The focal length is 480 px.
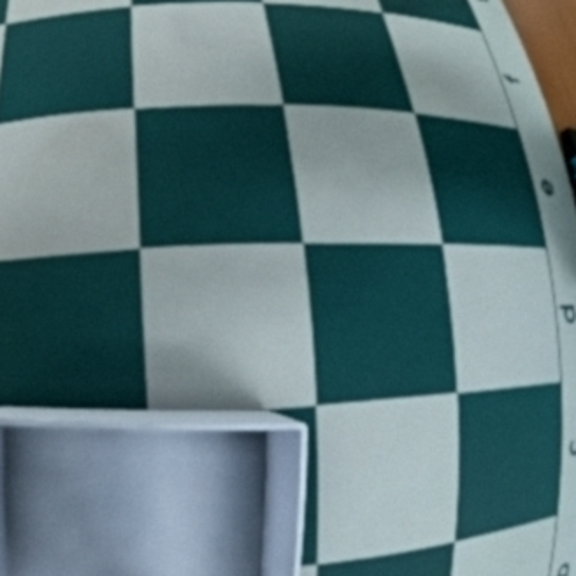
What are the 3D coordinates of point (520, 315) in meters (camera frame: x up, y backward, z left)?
(-0.008, -0.187, -0.098)

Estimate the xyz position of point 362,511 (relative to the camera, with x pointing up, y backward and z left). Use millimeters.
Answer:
(-77, -158, -30)

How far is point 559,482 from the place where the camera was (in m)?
0.179

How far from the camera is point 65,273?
15.2 cm

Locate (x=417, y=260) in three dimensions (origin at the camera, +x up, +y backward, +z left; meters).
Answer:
(0.011, -0.180, -0.049)

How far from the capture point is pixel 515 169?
202 millimetres

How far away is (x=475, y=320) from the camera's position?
0.182 metres

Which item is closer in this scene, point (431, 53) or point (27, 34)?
point (27, 34)

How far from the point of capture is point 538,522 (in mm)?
174

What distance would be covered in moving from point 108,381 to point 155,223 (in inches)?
2.25

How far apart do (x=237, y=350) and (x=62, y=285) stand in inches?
2.53

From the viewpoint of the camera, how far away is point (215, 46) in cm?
18.2

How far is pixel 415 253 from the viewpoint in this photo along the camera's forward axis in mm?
181

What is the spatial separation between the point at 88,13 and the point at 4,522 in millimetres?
209

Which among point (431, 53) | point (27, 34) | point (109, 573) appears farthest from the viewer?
point (431, 53)

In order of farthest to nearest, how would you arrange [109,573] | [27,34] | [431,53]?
1. [431,53]
2. [27,34]
3. [109,573]

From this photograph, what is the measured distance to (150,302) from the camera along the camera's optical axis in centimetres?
15.6

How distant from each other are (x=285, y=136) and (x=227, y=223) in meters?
0.043

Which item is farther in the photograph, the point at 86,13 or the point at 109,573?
the point at 86,13

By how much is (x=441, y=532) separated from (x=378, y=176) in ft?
0.449

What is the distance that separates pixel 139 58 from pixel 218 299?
0.341 ft

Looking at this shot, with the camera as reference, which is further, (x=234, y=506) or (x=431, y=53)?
(x=431, y=53)

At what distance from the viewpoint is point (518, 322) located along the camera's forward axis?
18.7 centimetres
